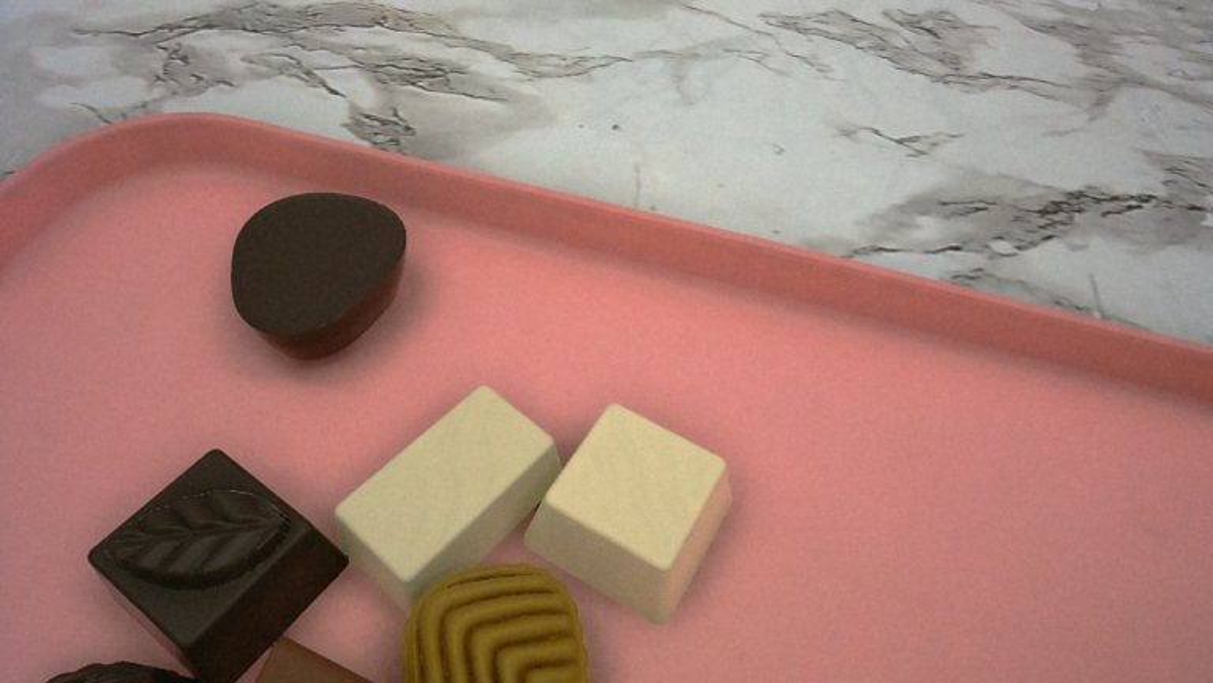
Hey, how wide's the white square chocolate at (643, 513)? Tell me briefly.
About 0.029 m, judging by the image.

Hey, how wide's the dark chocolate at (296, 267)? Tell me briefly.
About 0.032 m, judging by the image.

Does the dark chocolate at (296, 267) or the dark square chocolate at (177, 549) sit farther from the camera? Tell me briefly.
The dark chocolate is deeper.

